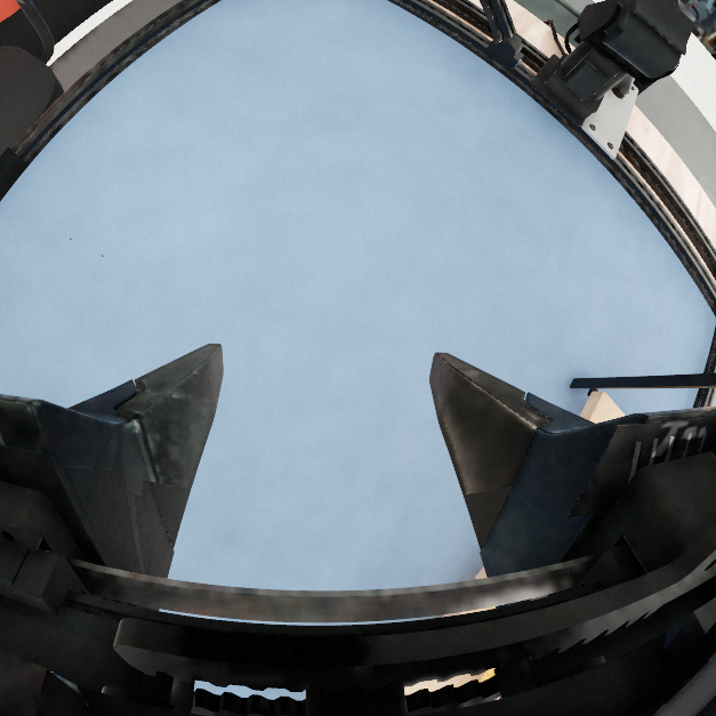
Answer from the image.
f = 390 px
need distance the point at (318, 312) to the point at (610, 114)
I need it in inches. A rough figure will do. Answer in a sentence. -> The segment joining the point at (318, 312) and the point at (610, 114) has a length of 17 inches.
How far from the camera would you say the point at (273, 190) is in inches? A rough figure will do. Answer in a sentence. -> In this image, the depth of the point at (273, 190) is roughly 11 inches.
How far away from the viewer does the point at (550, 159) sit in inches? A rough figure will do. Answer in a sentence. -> The camera sees the point at (550, 159) at a depth of 13 inches.
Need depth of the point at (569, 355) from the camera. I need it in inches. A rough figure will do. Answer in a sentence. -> From where the picture was taken, the point at (569, 355) is about 13 inches away.
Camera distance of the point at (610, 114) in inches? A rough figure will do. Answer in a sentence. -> The distance between the lens and the point at (610, 114) is 13 inches.
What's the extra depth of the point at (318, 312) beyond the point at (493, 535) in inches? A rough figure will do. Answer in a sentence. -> Depth-wise, the point at (318, 312) exceeds the point at (493, 535) by 8 inches.
